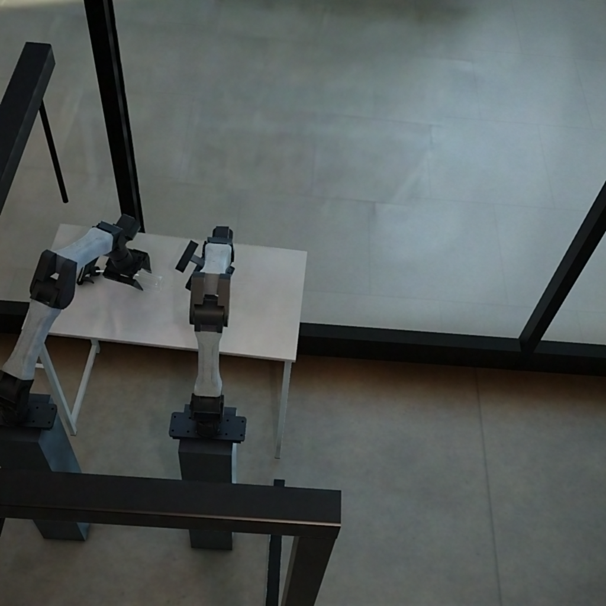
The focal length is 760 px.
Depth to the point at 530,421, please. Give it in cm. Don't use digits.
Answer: three hundred centimetres
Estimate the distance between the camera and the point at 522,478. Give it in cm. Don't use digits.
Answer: two hundred eighty-six centimetres
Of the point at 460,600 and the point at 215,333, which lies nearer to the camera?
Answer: the point at 215,333
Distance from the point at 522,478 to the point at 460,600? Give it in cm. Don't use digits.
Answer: fifty-three centimetres
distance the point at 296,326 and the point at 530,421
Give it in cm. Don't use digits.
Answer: one hundred twenty-two centimetres
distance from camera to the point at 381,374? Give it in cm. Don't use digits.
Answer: three hundred eight centimetres
